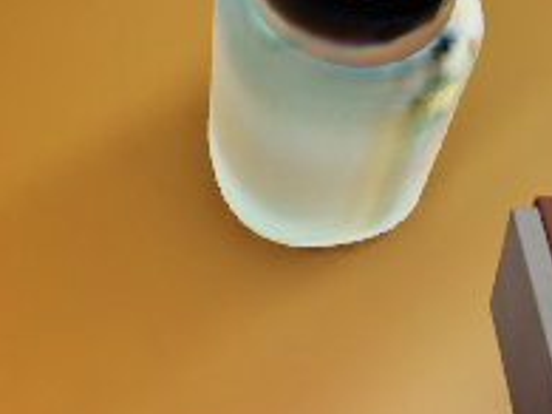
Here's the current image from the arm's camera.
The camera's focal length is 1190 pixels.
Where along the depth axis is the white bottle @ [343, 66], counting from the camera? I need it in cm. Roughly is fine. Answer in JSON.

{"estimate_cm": 25}

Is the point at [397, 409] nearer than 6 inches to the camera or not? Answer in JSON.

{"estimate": false}

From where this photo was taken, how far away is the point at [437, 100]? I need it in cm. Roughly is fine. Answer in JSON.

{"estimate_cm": 26}

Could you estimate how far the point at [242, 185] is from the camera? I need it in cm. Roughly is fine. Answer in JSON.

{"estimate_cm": 30}

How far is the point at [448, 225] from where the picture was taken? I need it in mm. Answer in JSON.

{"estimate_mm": 327}

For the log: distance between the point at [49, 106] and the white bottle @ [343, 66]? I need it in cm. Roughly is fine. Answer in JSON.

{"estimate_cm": 11}

